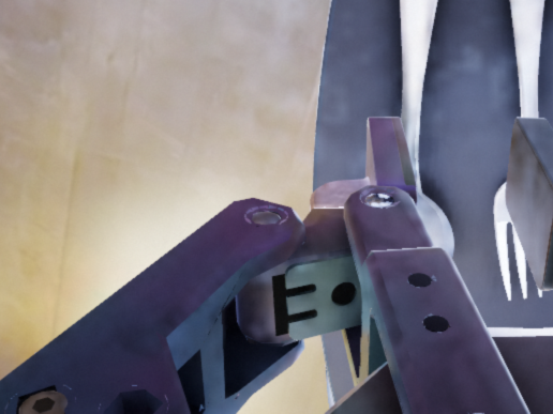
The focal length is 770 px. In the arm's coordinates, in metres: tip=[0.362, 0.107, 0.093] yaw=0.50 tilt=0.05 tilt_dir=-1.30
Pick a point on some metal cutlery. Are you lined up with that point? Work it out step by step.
Metal cutlery: pixel (523, 21)
Going straight down, the gripper lands at: (417, 29)
Gap right in the picture: about 0.034 m
Gap up in the picture: about 0.002 m
Picture right, in the arm's axes = (cos(yaw), sin(yaw)) = (cos(0.50), sin(0.50)) = (0.878, 0.479)
Picture up, in the arm's axes = (-sin(yaw), cos(yaw)) = (-0.479, 0.878)
Move = gap right * picture right + gap up * picture up = 0.034 * (0.878, 0.479) + 0.002 * (-0.479, 0.878) = (0.029, 0.018) m
Target = tip + move = (0.362, 0.107) + (0.029, 0.018) = (0.391, 0.125) m
Length of the move = sqrt(0.029^2 + 0.018^2) = 0.034 m
Lined up (within 0.02 m)? 0.034 >= 0.02, so no
